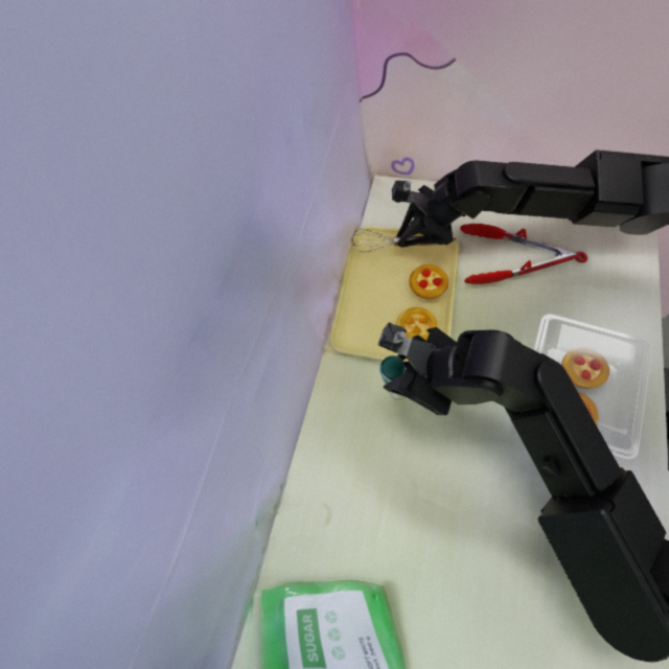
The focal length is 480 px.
**Camera-to-pixel <576, 198> range in cm?**
approximately 79.1 centimeters

**I want to know how far the tart located at <425, 285> is from the camera. (in cm)**
approximately 90.2 centimeters

**Which is at a greater distance from the camera, pixel <666, 358> or pixel <636, 549>?**
pixel <666, 358>

**Checking: how far is pixel <346, 325> from my camera right now in cm?**
approximately 91.2 centimeters

**How far is pixel <523, 388> from where the picture was taken in cm?**
approximately 54.1 centimeters

